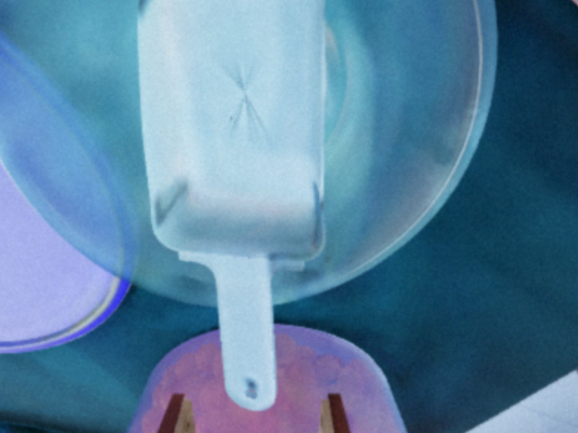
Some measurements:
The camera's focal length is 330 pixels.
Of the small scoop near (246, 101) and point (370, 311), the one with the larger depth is point (370, 311).
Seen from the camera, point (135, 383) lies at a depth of 233 millimetres.
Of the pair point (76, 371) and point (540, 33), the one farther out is point (76, 371).
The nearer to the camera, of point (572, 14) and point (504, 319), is point (572, 14).
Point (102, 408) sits 251 millimetres from the camera.
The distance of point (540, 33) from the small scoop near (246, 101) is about 107 millimetres.
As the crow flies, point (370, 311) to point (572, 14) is 158 millimetres.
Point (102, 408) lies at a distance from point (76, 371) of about 49 millimetres.
